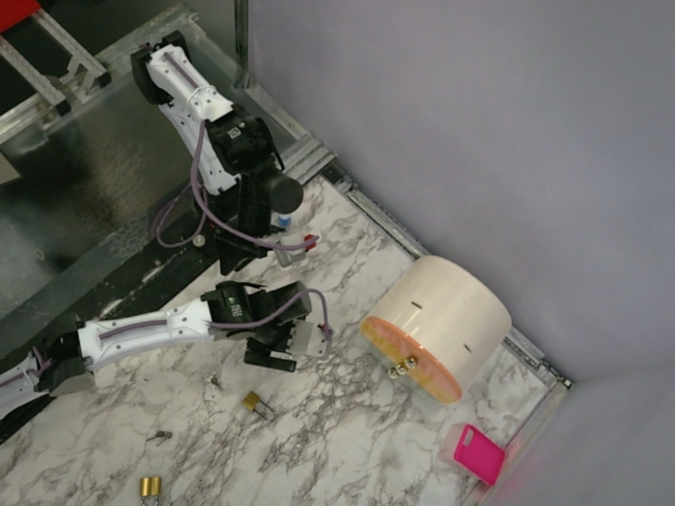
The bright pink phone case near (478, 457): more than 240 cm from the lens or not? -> no
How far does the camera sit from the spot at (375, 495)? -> 108.5 cm
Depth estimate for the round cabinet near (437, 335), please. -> 94.7 cm
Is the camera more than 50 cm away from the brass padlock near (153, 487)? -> yes
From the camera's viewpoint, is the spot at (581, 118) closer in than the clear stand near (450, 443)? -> yes
